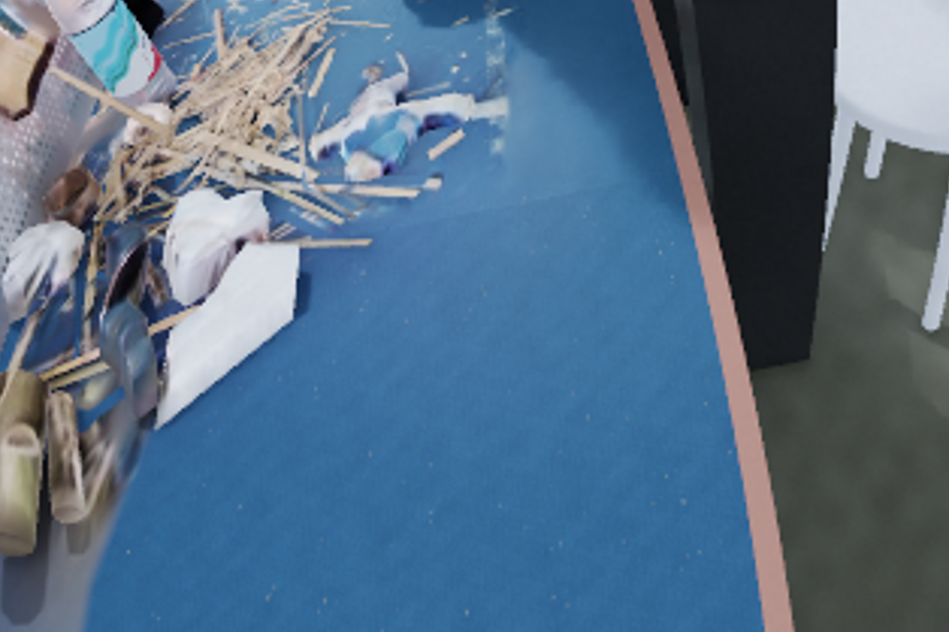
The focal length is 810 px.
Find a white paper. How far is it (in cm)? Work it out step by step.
Location: (194, 352)
Edges: (157, 409), (299, 247)
Size in pixels = sqrt((299 - 157)^2 + (409 - 247)^2) = 215 px
True size ≈ 15.5 cm
Distance from the camera = focal length * true size / size in pixels = 810 * 15.5 / 215 = 58.4 cm
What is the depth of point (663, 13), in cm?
141.8
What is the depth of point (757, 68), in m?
0.741
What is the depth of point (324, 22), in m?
0.785
